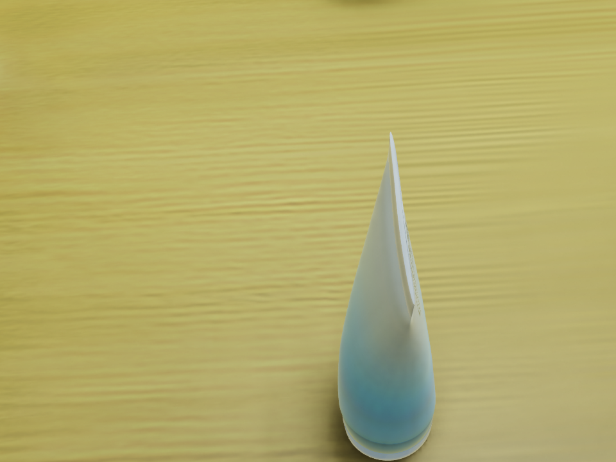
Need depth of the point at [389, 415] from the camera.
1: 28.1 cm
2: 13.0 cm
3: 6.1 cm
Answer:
1
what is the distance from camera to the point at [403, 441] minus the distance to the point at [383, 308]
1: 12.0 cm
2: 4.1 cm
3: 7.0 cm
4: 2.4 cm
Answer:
3
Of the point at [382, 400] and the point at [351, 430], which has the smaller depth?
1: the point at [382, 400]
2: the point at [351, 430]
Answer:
1
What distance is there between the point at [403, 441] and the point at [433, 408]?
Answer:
1.5 cm
